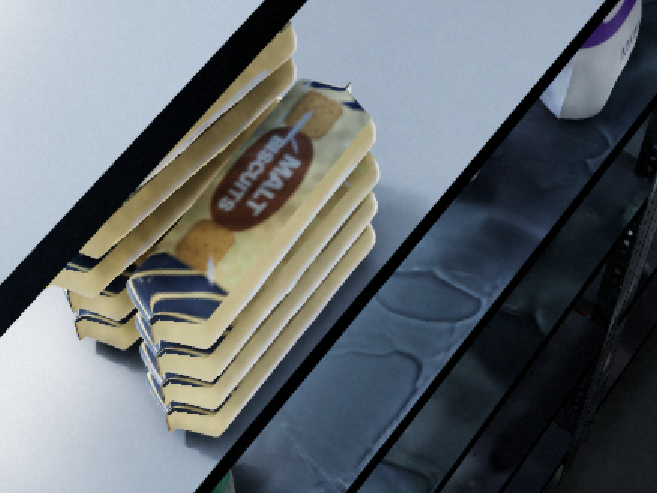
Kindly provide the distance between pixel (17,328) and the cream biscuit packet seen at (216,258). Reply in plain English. Looks like 8.8 in.
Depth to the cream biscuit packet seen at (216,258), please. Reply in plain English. Roughly 40.3 in from the viewpoint.
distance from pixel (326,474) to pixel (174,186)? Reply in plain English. Estimated: 20.8 in.
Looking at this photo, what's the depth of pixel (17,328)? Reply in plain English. Looks like 46.7 in.
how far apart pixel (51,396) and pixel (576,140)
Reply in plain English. 28.8 in or so.
